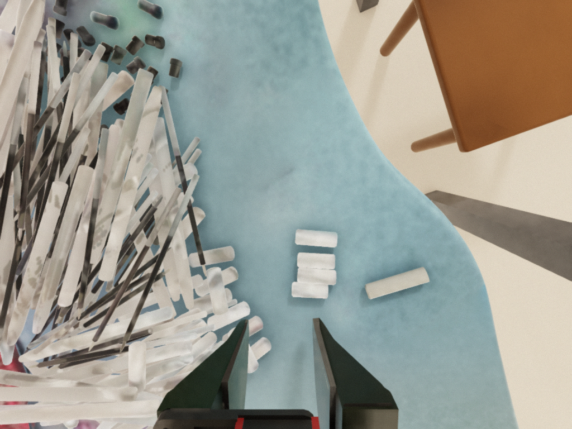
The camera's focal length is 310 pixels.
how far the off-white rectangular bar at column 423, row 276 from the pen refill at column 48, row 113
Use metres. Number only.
0.262
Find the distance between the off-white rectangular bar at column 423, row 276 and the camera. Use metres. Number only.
0.204
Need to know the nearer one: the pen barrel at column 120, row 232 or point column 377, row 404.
point column 377, row 404
